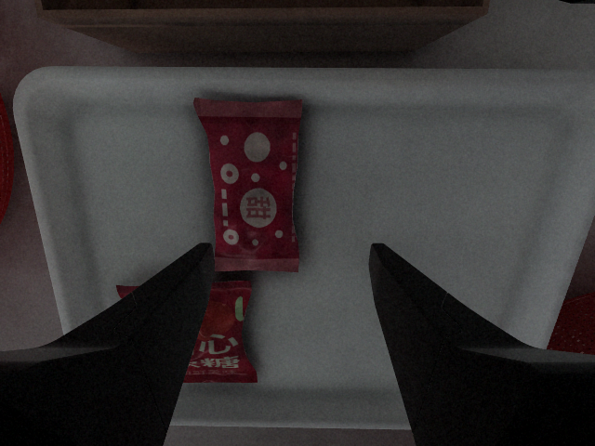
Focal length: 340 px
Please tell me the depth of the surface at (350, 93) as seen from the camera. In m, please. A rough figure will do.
0.17 m, roughly.
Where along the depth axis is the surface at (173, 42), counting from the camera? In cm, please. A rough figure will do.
Its depth is about 21 cm.
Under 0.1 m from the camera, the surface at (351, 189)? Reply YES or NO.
NO
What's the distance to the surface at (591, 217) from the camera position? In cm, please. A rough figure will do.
It's about 18 cm away.
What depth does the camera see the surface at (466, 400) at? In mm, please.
Roughly 65 mm from the viewpoint.
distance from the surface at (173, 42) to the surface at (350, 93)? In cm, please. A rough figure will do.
Looks like 12 cm.
